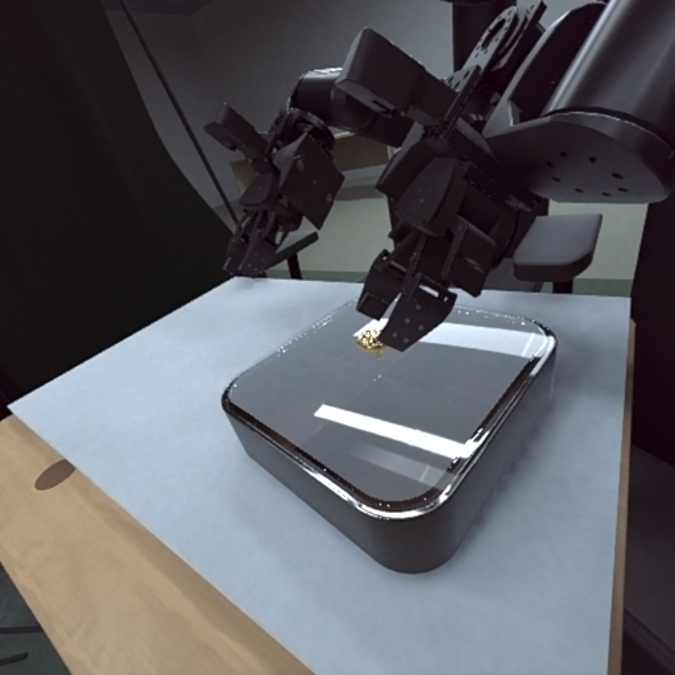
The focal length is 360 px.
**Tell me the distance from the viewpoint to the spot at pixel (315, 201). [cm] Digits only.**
50.0

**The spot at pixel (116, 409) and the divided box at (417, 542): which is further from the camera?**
spot at pixel (116, 409)

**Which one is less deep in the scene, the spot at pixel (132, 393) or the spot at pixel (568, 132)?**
spot at pixel (568, 132)

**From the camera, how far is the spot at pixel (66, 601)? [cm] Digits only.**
30.9

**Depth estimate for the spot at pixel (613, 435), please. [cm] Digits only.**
30.8

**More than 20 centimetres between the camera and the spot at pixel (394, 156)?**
yes

